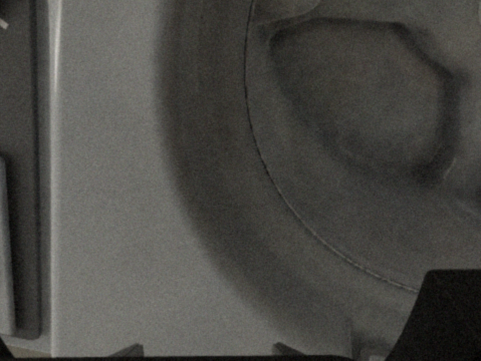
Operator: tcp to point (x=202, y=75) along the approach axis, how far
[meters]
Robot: 0.047 meters
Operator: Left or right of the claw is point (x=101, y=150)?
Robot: left
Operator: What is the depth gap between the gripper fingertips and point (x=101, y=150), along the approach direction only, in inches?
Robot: 1.0 inches
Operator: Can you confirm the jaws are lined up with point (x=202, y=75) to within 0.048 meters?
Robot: no
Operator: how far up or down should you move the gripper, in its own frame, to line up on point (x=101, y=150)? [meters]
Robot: up 0.057 meters
